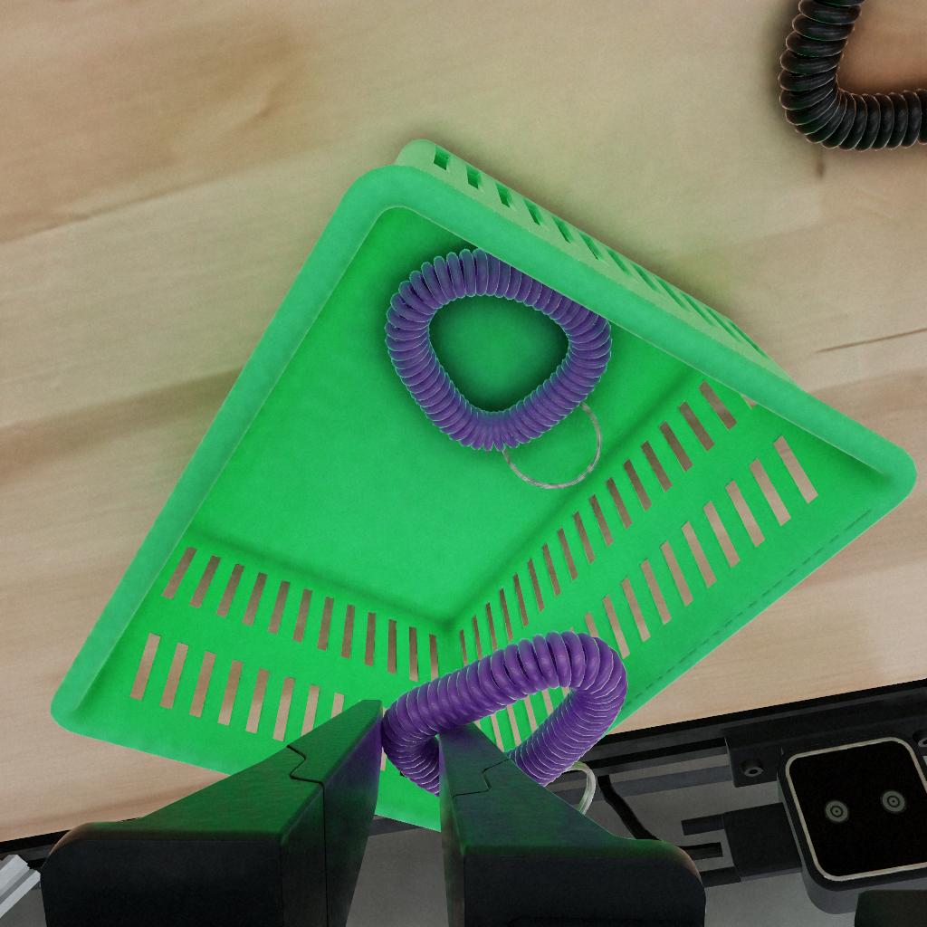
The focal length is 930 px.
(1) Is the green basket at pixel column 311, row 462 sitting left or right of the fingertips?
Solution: Left.
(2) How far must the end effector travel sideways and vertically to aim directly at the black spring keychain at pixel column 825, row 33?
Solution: Right by 73 millimeters, up by 127 millimeters.
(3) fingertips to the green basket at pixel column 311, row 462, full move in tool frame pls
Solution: Left by 28 millimeters, up by 33 millimeters, forward by 65 millimeters.
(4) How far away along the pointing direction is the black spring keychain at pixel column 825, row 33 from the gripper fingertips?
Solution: 17 millimeters.
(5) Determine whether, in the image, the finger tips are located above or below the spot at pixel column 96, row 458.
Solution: Below.
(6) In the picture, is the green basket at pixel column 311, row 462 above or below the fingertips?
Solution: Above.
